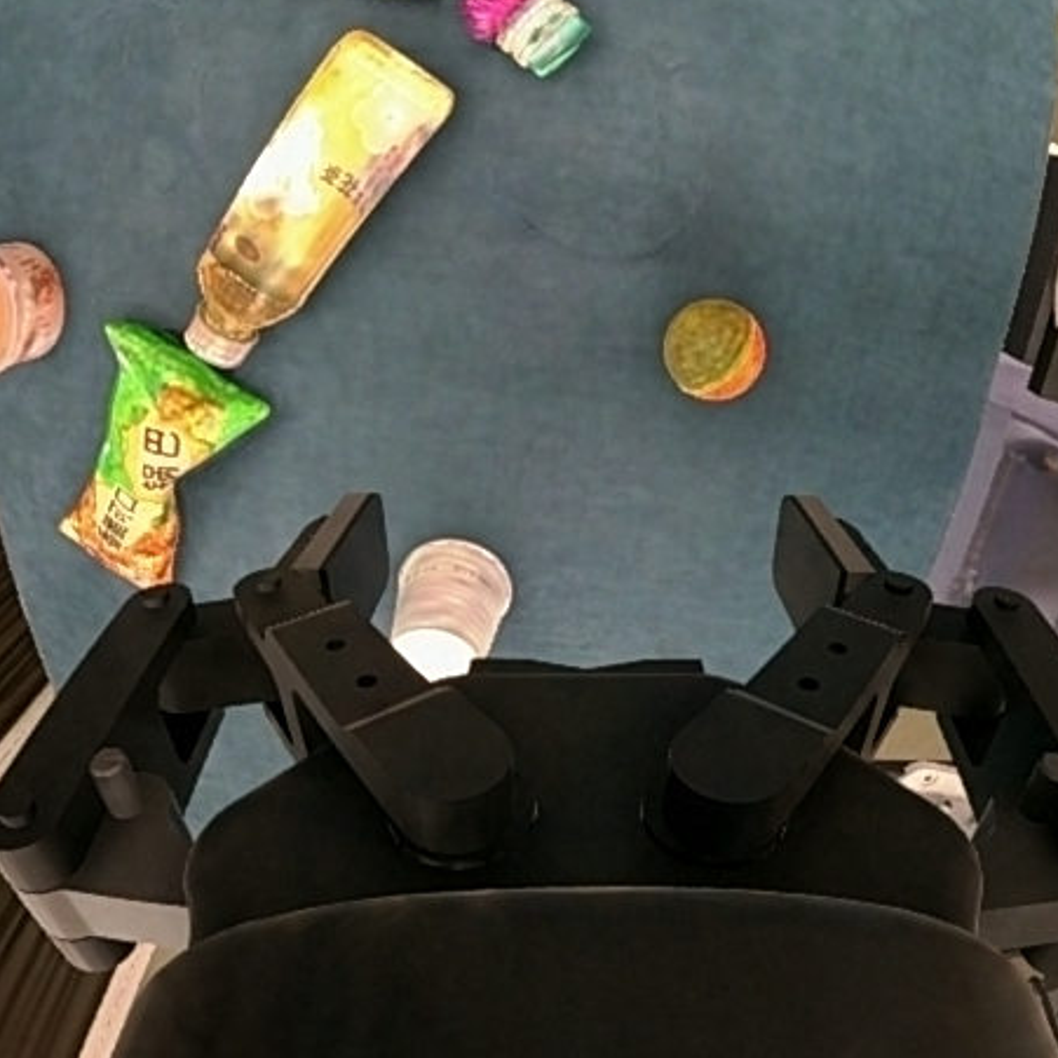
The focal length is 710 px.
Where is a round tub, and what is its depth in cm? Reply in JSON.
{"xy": [29, 277], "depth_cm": 34.5}
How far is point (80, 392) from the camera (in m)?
0.41
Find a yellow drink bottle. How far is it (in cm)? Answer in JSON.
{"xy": [317, 207], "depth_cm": 30.0}
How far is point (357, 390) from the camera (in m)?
0.40
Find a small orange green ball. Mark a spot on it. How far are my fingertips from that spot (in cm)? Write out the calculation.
Where the fingertips would meet: pixel (581, 522), depth ≈ 15.6 cm
Small orange green ball: pixel (702, 362), depth ≈ 33.4 cm
Forward = object depth - fingertip depth = 33.4 - 15.6 = 17.8 cm
Right of the fingertips ≈ 7.0 cm
Down from the fingertips ≈ -7.6 cm
Straight-line distance = √(forward² + right² + down²) = √(17.8² + 7.0² + (-7.6)²) = 20.6 cm
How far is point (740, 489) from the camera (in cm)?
42.1
